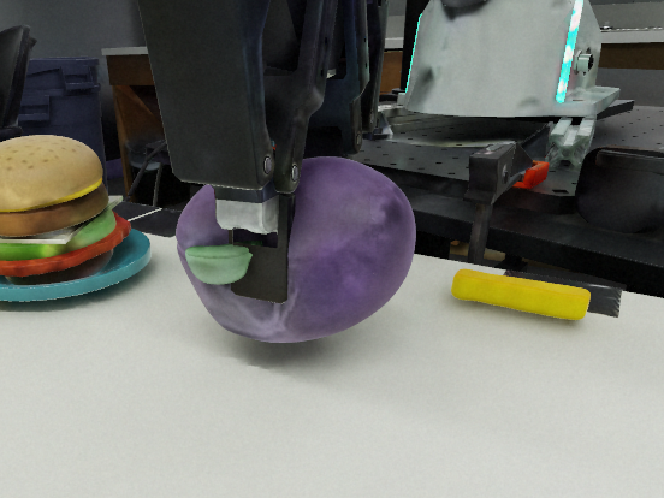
Query: Checking: how far is the tomato slice located at (63,259) from my camera right now? (in cm) Just the number.
Result: 24.7
Query: Does the gap between the lens and the purple toy eggplant located at (359,236) exceed 40 cm?
Result: No
Query: What distance separates the black chair located at (9,69) from the camera? (in cm) Just the number.
Result: 172.2
Query: i need the depth for the lettuce leaf located at (25,253)
(in cm) Just the number.
Result: 24.4
